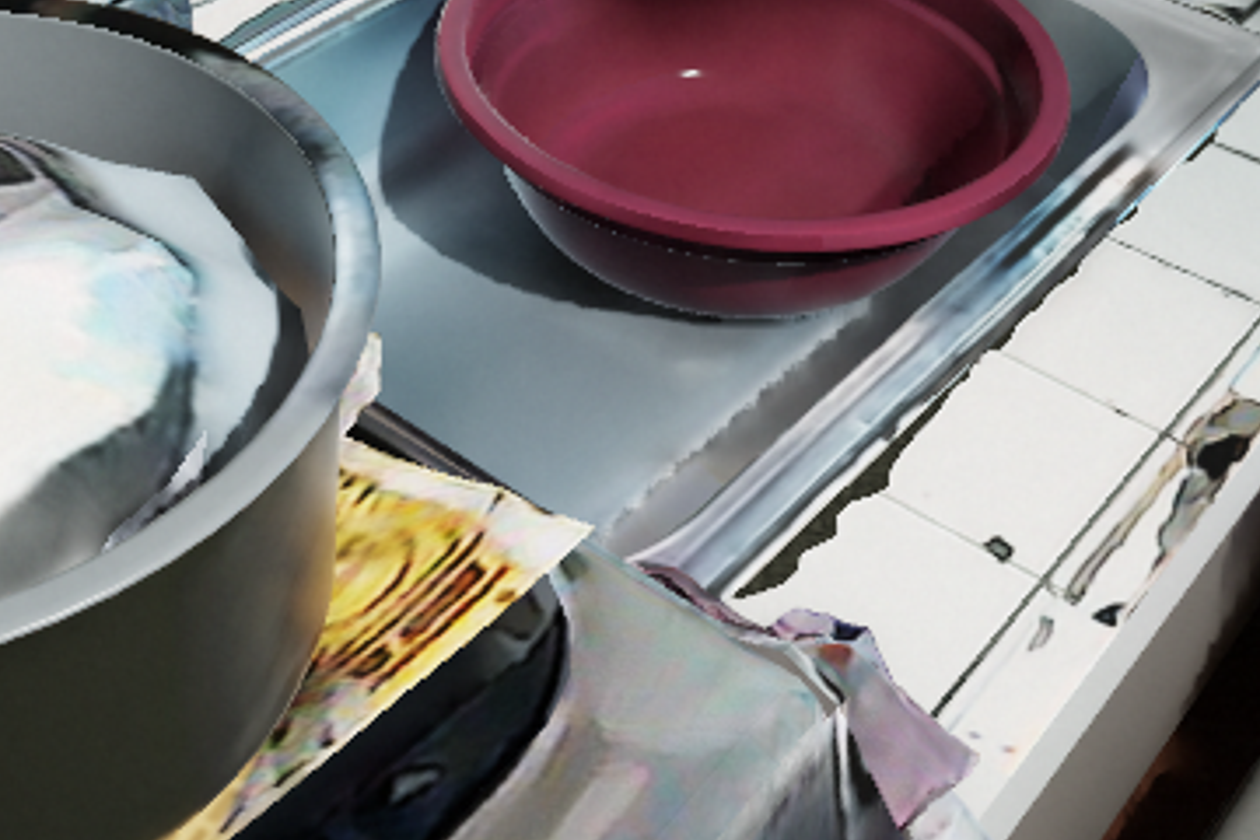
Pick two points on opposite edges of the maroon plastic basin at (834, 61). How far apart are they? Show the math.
Real size ≈ 31.1 cm
Edges: (452, 108), (1070, 108)
Apparent size = 1070 − 452 = 618 px
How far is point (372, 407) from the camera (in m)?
0.536
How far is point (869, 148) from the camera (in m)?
1.048
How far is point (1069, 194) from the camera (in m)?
0.857
